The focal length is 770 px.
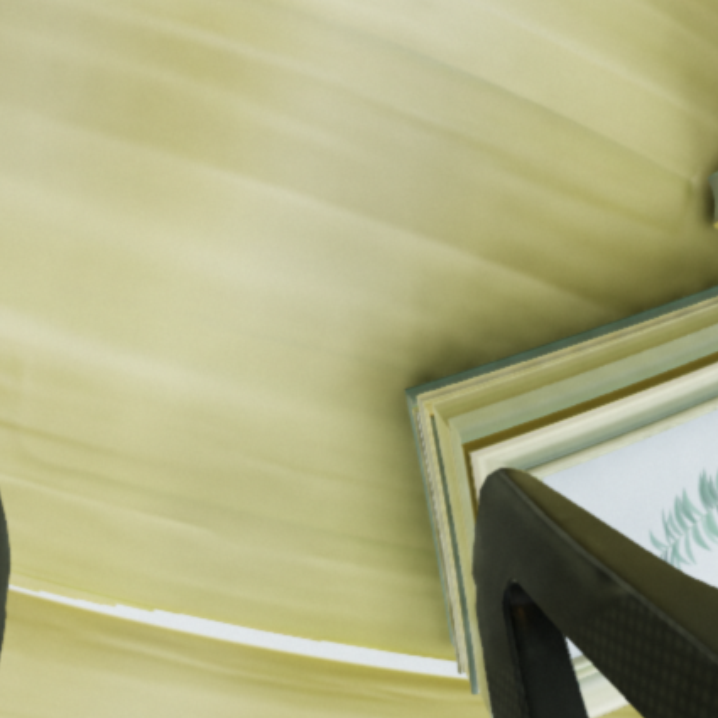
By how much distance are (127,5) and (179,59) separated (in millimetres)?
25

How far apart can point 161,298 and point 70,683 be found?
0.20 m

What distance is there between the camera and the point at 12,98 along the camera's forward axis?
223 mm

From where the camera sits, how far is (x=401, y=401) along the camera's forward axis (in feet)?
0.97

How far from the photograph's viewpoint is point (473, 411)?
230 millimetres

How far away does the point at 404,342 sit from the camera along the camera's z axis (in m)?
0.29

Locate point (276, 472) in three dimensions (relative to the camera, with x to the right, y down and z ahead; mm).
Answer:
(-32, 44, 296)

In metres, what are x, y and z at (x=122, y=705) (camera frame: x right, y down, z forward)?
(-0.107, 0.168, 0.330)

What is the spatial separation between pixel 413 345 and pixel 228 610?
5.51 inches

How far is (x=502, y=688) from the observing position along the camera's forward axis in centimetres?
9.0

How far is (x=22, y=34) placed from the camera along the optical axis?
21.6 cm

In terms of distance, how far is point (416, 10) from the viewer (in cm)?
24.2

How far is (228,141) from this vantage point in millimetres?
245

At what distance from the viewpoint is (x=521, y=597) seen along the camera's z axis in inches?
3.61

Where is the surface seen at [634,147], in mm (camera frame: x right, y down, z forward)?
(108, -79, 278)

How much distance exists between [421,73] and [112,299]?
133mm
